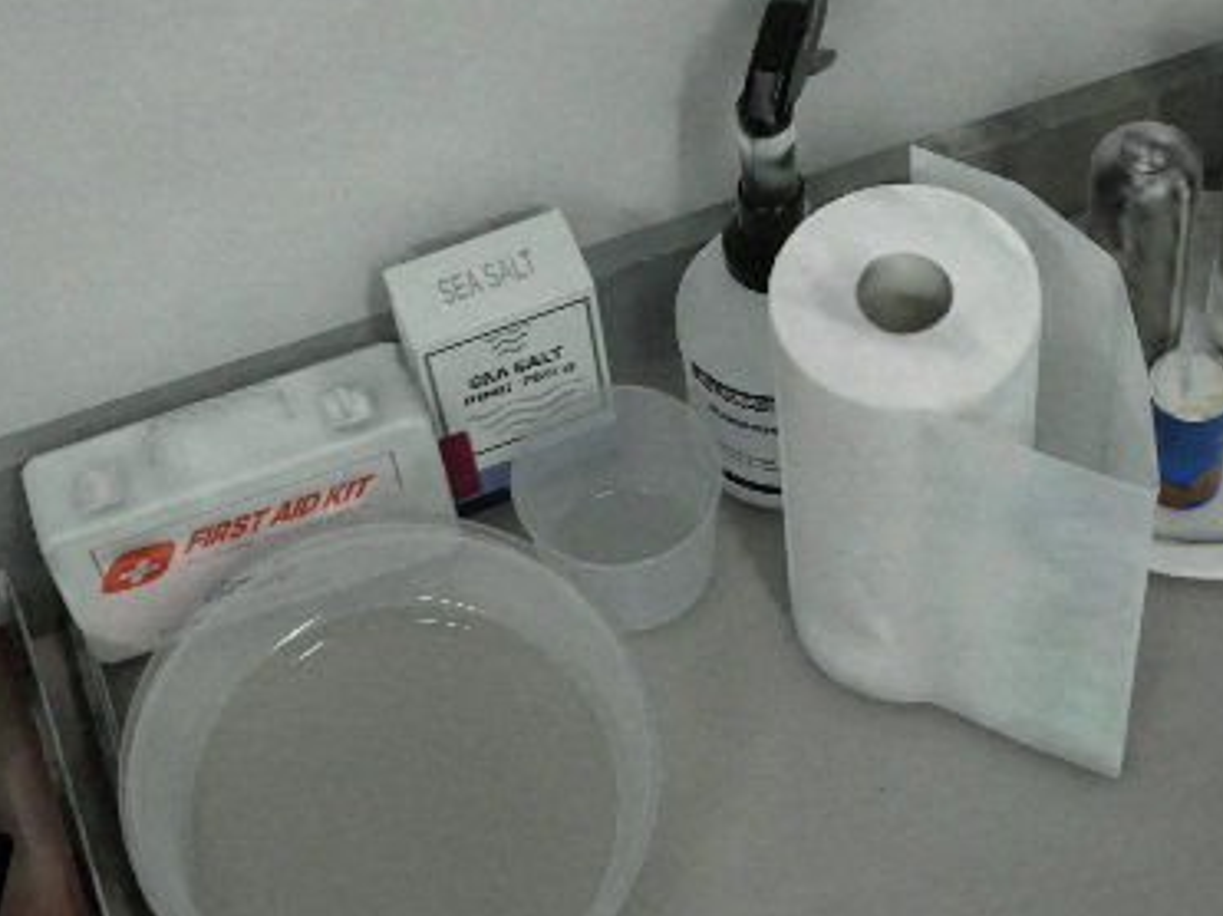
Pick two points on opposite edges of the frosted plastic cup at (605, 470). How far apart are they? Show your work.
True size ≈ 11.6 cm
Edge pixels: (542, 411), (711, 568)
Size in pixels = √((711 − 542)² + (568 − 411)²) = 231 px
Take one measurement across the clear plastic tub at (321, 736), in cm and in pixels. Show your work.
True size ≈ 25.6 cm
Edge pixels: (119, 774), (661, 774)
Size in pixels = 661 − 119 = 542 px
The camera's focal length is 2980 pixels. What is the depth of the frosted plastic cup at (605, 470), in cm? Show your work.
Depth = focal length × true size ÷ size in pixels = 2980 × 11.6 ÷ 231 = 149.6 cm
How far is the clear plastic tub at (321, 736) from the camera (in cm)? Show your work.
Depth = focal length × true size ÷ size in pixels = 2980 × 25.6 ÷ 542 = 140.8 cm
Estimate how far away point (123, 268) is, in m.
1.425
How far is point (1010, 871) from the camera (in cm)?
140.0
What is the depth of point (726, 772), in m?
1.451
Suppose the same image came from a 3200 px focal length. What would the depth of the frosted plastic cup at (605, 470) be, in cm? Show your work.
Depth = focal length × true size ÷ size in pixels = 3200 × 11.6 ÷ 231 = 160.7 cm
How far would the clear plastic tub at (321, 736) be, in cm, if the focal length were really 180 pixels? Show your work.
Depth = focal length × true size ÷ size in pixels = 180 × 25.6 ÷ 542 = 8.5 cm
